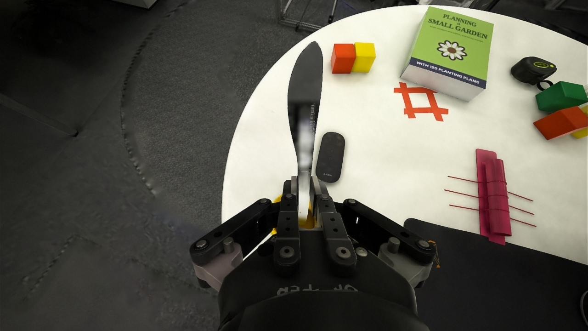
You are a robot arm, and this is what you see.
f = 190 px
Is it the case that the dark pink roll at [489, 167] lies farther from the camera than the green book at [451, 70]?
nope

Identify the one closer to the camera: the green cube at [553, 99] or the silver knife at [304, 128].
silver knife

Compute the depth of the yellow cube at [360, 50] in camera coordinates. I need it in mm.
462

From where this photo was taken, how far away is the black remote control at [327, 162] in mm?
396

